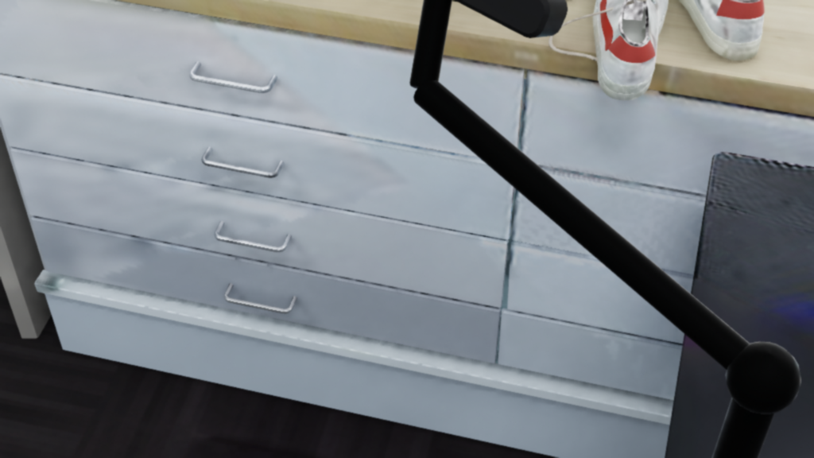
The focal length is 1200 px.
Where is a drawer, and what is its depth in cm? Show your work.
Location: (211, 212)
Edges: (19, 182), (505, 273)
Size in pixels = √((505 - 19)² + (273 - 182)²) = 494 px
Real size ≈ 76.6 cm
Depth = focal length · real size / size in pixels = 1200 · 76.6 / 494 = 186.1 cm
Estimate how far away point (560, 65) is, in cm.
144.8
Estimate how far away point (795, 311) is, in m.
1.175
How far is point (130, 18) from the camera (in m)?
1.576
